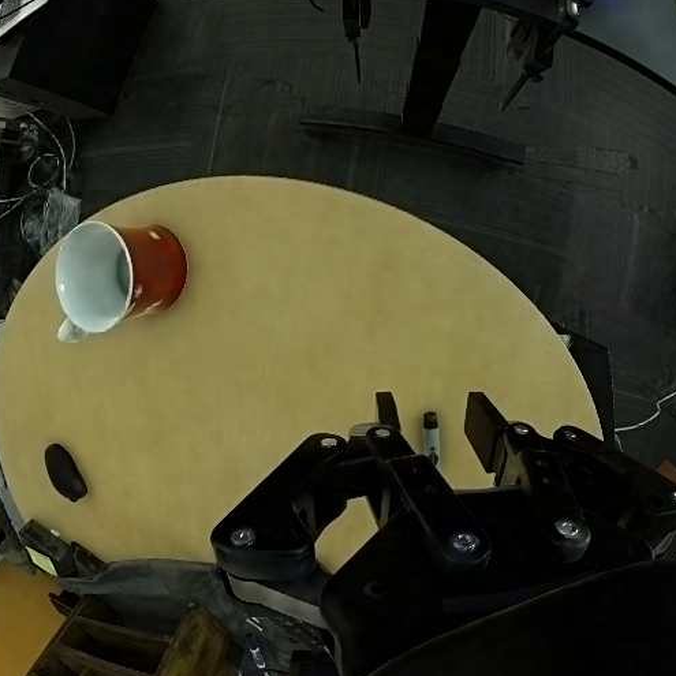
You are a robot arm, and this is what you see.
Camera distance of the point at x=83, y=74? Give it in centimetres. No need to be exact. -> 73 centimetres
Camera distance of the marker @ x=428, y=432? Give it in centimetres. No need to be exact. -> 33 centimetres
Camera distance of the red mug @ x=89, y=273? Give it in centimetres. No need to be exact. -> 28 centimetres
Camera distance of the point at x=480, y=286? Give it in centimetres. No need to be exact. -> 30 centimetres
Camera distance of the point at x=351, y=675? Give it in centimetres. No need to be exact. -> 4 centimetres
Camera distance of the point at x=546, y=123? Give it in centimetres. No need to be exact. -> 85 centimetres
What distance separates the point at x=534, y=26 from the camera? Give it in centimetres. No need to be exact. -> 26 centimetres
